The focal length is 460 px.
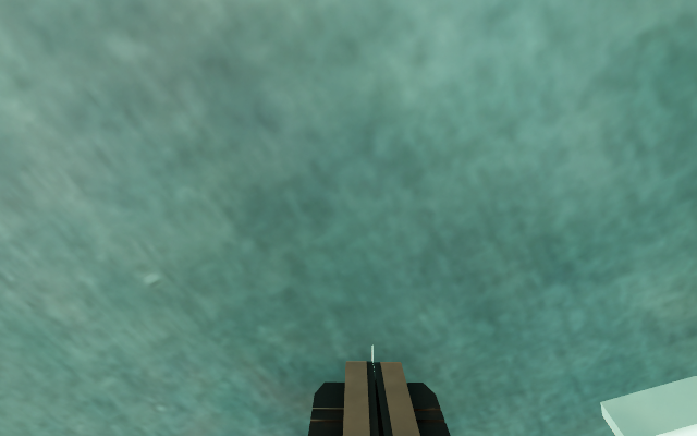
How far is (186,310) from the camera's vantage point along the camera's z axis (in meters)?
0.144

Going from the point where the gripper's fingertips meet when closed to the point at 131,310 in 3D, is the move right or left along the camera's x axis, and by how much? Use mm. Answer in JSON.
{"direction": "left", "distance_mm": 74}

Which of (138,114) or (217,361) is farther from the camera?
(217,361)

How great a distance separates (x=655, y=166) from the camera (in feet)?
0.406

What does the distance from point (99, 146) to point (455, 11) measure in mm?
96

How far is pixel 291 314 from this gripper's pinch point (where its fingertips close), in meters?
0.046

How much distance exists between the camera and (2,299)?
142mm

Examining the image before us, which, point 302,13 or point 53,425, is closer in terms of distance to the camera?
point 302,13

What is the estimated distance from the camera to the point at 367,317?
0.478 ft

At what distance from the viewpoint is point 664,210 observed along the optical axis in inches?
5.10

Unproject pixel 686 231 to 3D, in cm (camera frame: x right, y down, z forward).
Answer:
(9.7, 0.4, 13.2)

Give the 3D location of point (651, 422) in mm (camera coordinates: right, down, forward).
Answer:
(76, 51, 114)

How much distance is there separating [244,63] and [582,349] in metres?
0.136

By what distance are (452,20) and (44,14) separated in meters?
0.096

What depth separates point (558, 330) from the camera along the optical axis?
0.148 metres

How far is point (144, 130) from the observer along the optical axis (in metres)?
0.119

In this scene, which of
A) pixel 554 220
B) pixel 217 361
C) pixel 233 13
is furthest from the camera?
pixel 217 361

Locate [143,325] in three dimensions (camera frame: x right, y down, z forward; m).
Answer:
(-0.066, 0.034, 0.147)

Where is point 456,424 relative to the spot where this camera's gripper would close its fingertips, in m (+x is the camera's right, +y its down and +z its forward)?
(0.033, 0.029, 0.057)

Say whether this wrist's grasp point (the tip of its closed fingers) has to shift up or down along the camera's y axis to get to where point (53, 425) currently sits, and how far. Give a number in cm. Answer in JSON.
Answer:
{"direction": "down", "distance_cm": 2.9}

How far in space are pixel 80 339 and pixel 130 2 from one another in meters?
0.106

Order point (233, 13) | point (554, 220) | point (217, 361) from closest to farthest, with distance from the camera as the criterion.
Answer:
point (233, 13) → point (554, 220) → point (217, 361)

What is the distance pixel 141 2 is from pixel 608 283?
0.149m

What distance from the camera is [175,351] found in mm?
151

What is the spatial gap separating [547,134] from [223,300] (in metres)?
0.105

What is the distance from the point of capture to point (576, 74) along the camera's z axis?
113 millimetres

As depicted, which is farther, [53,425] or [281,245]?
[53,425]
